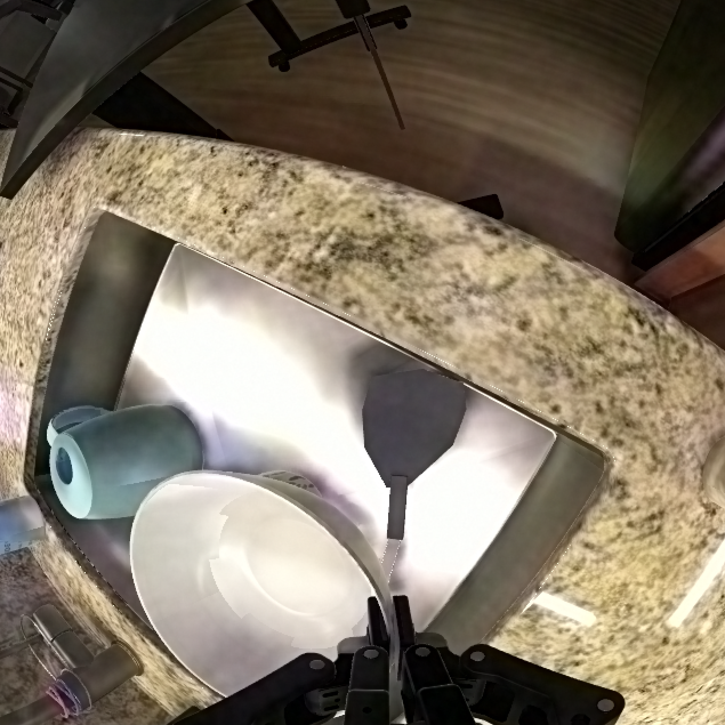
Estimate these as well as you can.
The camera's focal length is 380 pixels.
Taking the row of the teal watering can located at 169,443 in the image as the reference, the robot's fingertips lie below it.
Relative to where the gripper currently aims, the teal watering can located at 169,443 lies 22 cm left and 3 cm up.
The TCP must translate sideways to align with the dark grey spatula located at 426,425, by 5 cm right.
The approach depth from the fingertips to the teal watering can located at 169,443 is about 24 cm.
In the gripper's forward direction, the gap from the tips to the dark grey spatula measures 20 cm.
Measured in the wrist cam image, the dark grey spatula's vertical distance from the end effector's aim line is 6 cm up.
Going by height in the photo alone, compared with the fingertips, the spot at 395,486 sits higher.
